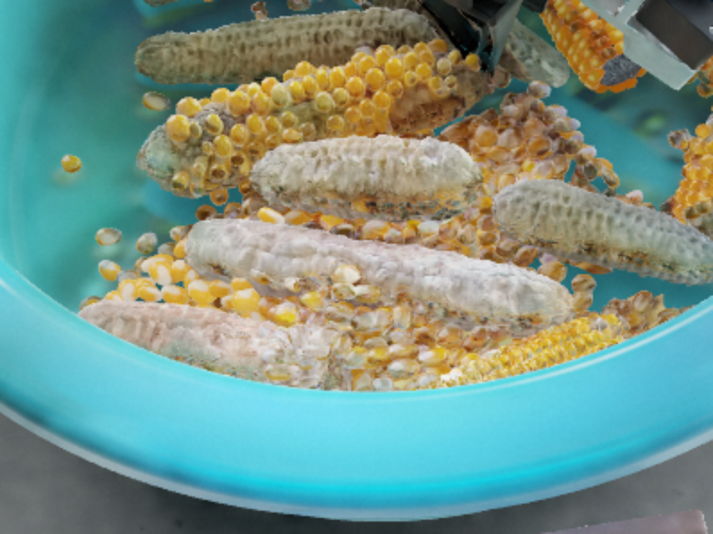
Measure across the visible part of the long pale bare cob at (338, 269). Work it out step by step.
Actual size: about 15.0 cm
Edges: (186, 242), (572, 311)
Size in pixels = sqrt((572 - 186)^2 + (311 - 242)^2) = 392 px
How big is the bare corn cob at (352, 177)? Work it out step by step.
Actual size: about 9.0 cm
Edges: (250, 173), (483, 183)
Size in pixels = sqrt((483 - 250)^2 + (183 - 173)^2) = 233 px
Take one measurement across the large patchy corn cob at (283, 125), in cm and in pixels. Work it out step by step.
Actual size: about 13.9 cm
Edges: (145, 169), (481, 64)
Size in pixels = sqrt((481 - 145)^2 + (169 - 64)^2) = 352 px
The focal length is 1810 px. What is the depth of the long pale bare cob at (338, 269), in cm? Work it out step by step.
Distance = focal length * actual size / size in pixels = 1810 * 15.0 / 392 = 69.3 cm
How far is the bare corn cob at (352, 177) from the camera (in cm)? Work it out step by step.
Distance = focal length * actual size / size in pixels = 1810 * 9.0 / 233 = 69.9 cm
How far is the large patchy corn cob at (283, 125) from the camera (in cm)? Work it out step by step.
Distance = focal length * actual size / size in pixels = 1810 * 13.9 / 352 = 71.5 cm
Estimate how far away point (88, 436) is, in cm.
52.0
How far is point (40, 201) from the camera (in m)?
0.73
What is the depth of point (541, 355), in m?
0.62
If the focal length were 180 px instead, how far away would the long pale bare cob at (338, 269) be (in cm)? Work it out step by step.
Distance = focal length * actual size / size in pixels = 180 * 15.0 / 392 = 6.9 cm
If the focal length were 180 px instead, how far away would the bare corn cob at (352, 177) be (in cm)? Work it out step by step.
Distance = focal length * actual size / size in pixels = 180 * 9.0 / 233 = 7.0 cm
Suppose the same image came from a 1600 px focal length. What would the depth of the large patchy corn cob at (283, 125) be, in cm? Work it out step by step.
Distance = focal length * actual size / size in pixels = 1600 * 13.9 / 352 = 63.2 cm
